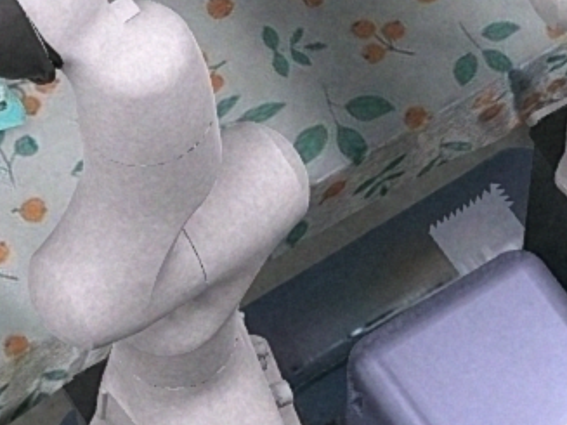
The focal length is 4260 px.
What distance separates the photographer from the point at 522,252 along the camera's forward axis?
3888 millimetres

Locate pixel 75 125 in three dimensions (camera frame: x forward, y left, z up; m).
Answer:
(3.967, 0.194, 0.081)

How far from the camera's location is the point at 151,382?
12.094 ft

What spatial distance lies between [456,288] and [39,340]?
38.3 centimetres

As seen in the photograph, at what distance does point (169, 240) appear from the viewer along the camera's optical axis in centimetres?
343.4

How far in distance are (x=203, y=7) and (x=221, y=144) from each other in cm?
61.5

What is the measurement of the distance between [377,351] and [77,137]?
1.182 ft

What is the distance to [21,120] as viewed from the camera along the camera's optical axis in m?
3.966

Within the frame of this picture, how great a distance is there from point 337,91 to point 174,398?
41.8cm

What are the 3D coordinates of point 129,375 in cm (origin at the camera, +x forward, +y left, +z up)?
(370.5, 13.4, -14.2)

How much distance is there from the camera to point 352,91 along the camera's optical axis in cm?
398.2

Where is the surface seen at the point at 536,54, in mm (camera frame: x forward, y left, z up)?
(4003, -237, 148)

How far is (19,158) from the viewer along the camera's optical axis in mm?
3952

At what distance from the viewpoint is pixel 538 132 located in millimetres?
3947

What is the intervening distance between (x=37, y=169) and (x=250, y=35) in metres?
0.241

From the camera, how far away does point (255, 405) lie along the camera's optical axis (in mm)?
3739

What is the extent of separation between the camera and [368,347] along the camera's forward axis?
384.0 centimetres

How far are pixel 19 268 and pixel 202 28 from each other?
0.298 m
